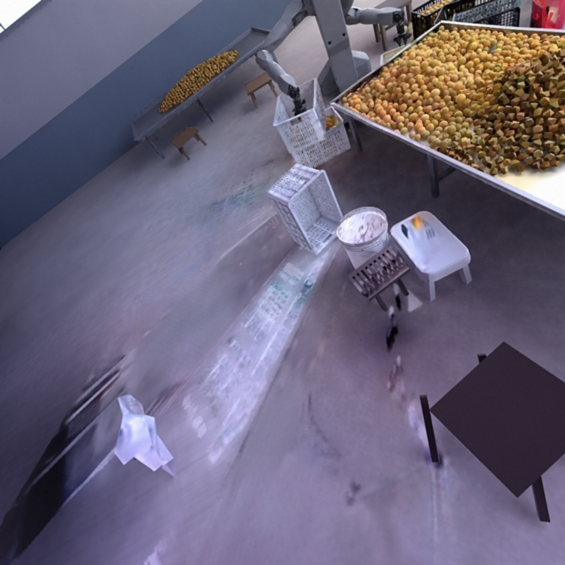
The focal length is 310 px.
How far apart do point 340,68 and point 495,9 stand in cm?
134.0

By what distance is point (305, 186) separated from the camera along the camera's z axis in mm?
1892

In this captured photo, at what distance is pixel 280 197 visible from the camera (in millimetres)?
1952

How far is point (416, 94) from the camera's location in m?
1.951

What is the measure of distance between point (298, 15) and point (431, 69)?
1.177 meters

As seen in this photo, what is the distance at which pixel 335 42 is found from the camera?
8.200 ft

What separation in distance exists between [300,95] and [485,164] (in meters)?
1.786

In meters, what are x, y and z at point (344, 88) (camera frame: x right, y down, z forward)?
(0.560, -1.753, 2.822)

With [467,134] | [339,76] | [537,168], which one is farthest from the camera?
[339,76]

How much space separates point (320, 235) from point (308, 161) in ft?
2.899

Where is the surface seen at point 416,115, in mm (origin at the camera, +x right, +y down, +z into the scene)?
(832, -1034, 1939)

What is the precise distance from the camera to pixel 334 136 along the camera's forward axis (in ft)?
8.837

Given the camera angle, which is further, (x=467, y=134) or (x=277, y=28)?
(x=277, y=28)

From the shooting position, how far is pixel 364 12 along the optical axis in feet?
8.580

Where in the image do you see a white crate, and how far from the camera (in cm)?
(292, 128), 249.3 cm

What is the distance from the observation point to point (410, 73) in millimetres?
1990

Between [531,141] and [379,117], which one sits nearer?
[531,141]

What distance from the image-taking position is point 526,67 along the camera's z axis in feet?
5.200
